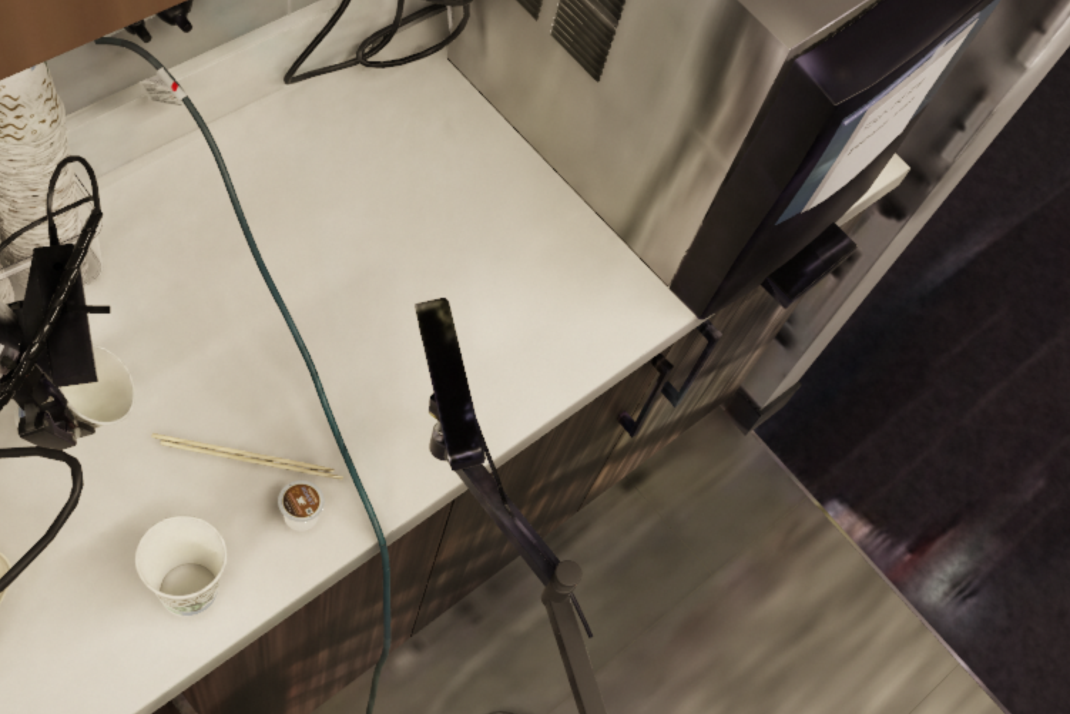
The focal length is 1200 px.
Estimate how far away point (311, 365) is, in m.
1.363
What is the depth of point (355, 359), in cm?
147.5
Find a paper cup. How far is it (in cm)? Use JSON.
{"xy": [200, 550], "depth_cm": 129.2}
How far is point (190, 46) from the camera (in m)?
1.454
